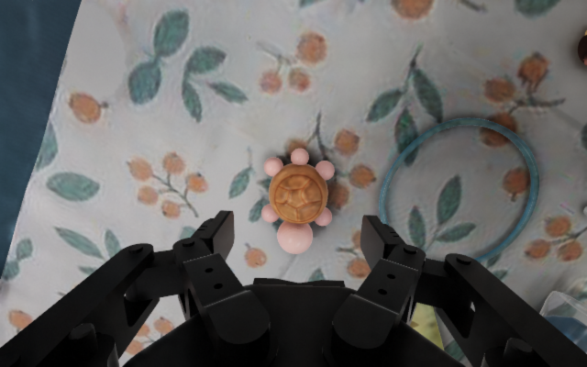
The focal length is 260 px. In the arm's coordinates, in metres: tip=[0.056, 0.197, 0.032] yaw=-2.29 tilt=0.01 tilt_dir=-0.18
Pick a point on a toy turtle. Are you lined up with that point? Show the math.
Toy turtle: pixel (298, 199)
Spot straight below the gripper: (297, 202)
Error right in the image ≈ 0.000 m
Error up in the image ≈ 0.003 m
Image right, in the arm's axes = (cos(yaw), sin(yaw)) = (cos(-2.29), sin(-2.29)) = (-0.659, -0.752)
Image up, in the arm's axes = (-sin(yaw), cos(yaw)) = (0.752, -0.659)
Move = error right · image right + error up · image up = 0.000 · (-0.659, -0.752) + 0.003 · (0.752, -0.659) = (0.002, -0.002) m
Target = tip + move = (0.056, 0.197) + (0.002, -0.002) = (0.058, 0.195) m
Distance to move = √(0.002² + (-0.002)²) = 0.003 m
Lined up (within 0.02 m)? 0.003 < 0.02, so yes
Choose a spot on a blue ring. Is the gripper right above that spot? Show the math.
Blue ring: pixel (387, 181)
Spot straight below the gripper: (297, 202)
Error right in the image ≈ 0.075 m
Error up in the image ≈ 0.013 m
Image right, in the arm's axes = (cos(yaw), sin(yaw)) = (cos(-2.29), sin(-2.29)) = (-0.659, -0.752)
Image up, in the arm's axes = (-sin(yaw), cos(yaw)) = (0.752, -0.659)
Move = error right · image right + error up · image up = 0.075 · (-0.659, -0.752) + 0.013 · (0.752, -0.659) = (-0.040, -0.065) m
Target = tip + move = (0.056, 0.197) + (-0.040, -0.065) = (0.016, 0.132) m
Distance to move = √((-0.040)² + (-0.065)²) = 0.076 m
Lined up (within 0.02 m)? 0.076 ≥ 0.02, so no
